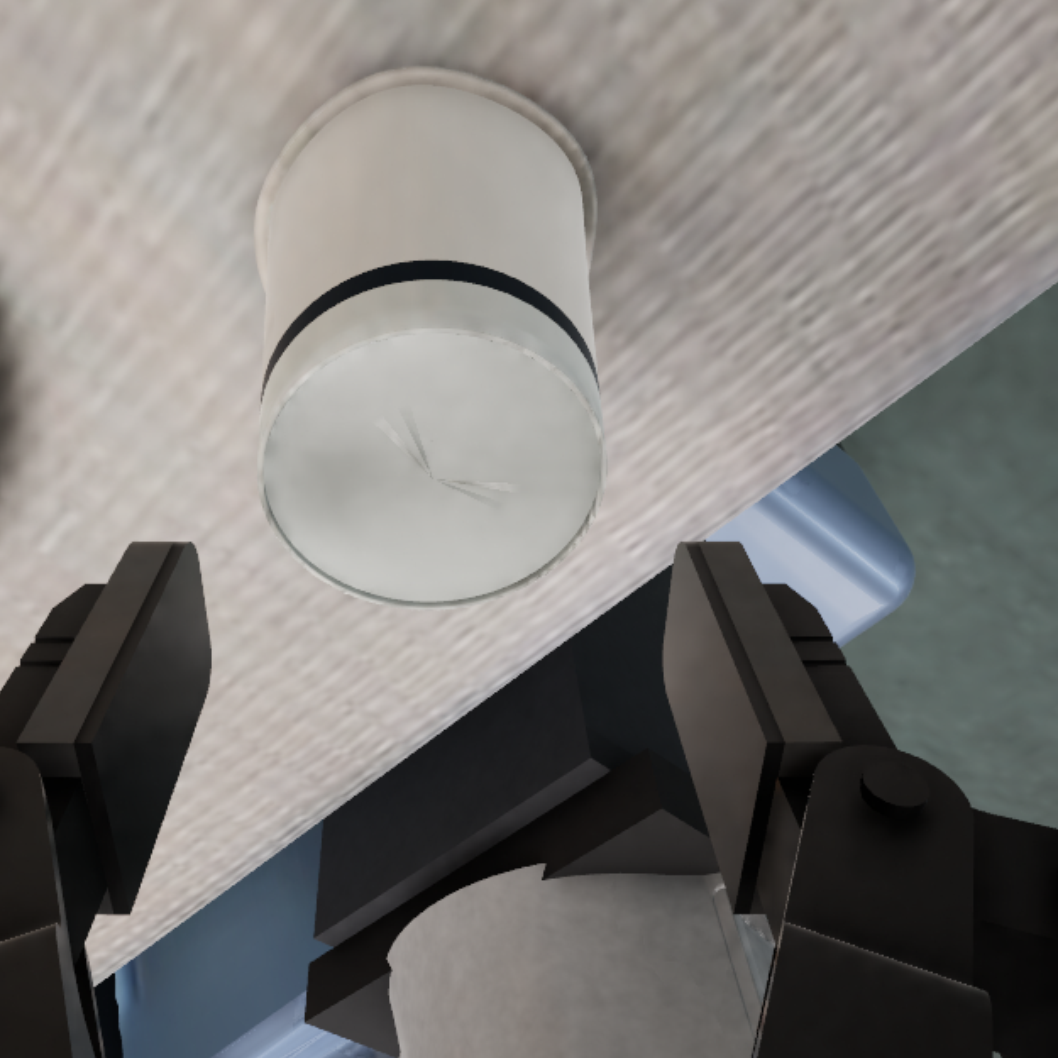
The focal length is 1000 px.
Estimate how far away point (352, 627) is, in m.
0.28
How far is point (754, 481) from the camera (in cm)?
25.0
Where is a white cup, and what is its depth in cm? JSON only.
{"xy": [390, 183], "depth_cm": 16.1}
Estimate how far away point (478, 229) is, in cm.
15.1
